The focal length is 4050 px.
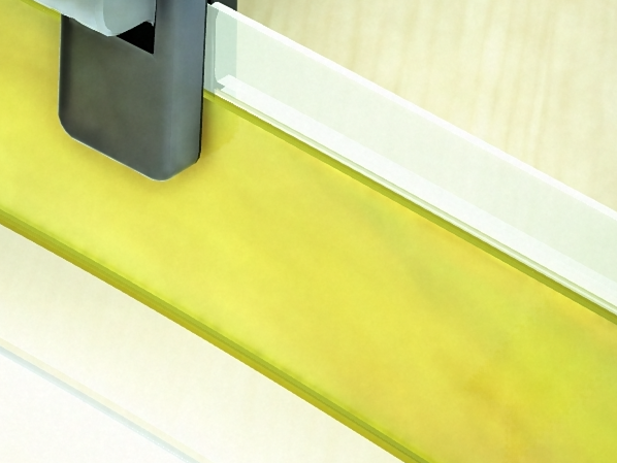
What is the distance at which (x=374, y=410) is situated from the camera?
567mm

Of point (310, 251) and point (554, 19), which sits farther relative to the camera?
point (554, 19)

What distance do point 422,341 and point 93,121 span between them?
0.187ft

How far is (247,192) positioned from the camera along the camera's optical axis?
56.5 cm

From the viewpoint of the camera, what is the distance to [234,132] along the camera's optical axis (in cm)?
56.1

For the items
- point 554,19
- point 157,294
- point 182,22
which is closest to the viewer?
point 182,22

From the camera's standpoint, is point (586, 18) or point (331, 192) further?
point (586, 18)

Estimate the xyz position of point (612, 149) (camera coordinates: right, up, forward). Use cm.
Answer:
(5.4, 1.5, 71.5)

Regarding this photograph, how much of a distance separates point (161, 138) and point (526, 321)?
60mm

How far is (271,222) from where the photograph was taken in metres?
0.56

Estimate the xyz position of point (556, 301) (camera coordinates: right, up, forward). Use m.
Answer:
(0.032, -0.009, 0.530)

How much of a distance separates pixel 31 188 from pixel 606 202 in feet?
0.46

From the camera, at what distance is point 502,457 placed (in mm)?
551

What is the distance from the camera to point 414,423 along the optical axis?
1.843 feet

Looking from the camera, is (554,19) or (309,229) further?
(554,19)

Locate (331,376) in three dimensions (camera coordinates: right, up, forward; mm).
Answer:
(3, -20, 570)

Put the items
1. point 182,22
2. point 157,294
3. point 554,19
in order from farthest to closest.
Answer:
point 554,19 > point 157,294 > point 182,22

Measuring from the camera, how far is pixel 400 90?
72.8 centimetres

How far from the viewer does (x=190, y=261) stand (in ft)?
1.91

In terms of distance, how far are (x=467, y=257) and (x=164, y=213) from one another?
0.195 ft

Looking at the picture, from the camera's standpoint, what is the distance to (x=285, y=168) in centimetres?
55.7

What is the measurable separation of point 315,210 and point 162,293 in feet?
0.14
